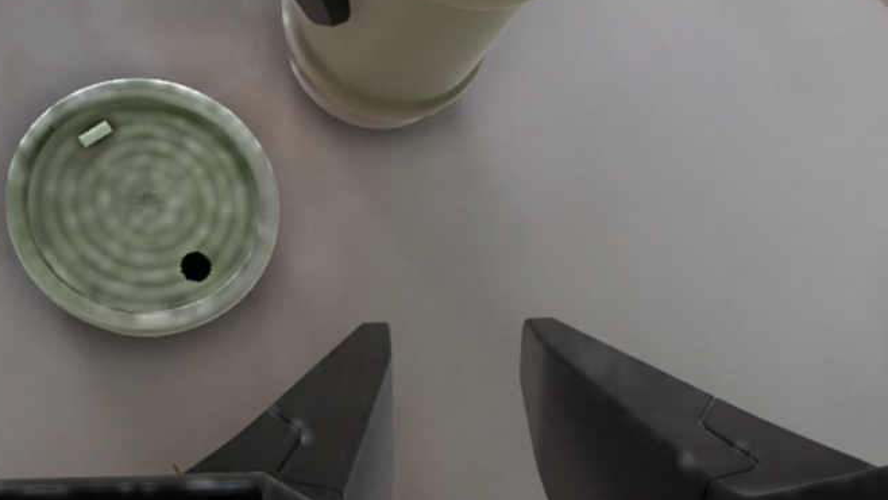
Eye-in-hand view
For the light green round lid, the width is 5.0 cm.
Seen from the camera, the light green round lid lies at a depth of 14.8 cm.
